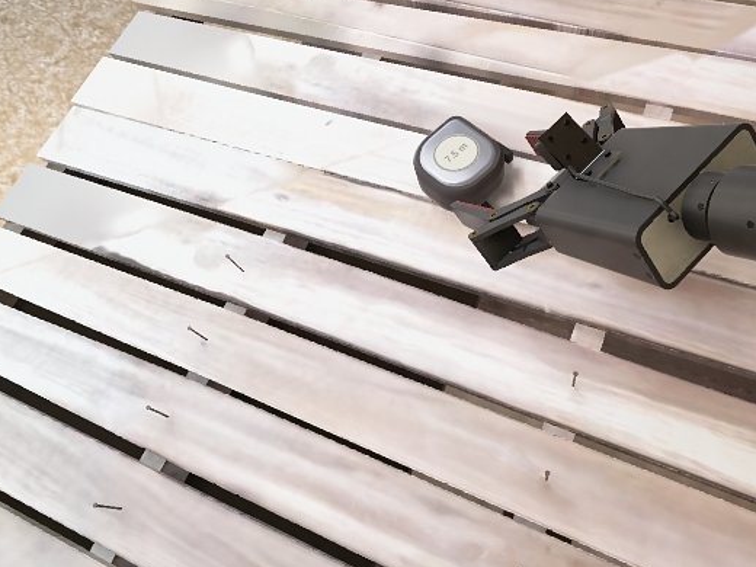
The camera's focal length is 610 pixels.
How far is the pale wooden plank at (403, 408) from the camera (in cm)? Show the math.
Physical size ≈ 6.6 cm
Endpoints: (384, 456), (414, 381)
Size in pixels = √((414 - 384)² + (456 - 381)²) = 81 px
Distance from the camera = focal length · physical size / size in pixels = 610 · 6.6 / 81 = 49.7 cm
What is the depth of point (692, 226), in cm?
31.6
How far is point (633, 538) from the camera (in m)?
0.447
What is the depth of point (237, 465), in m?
0.526
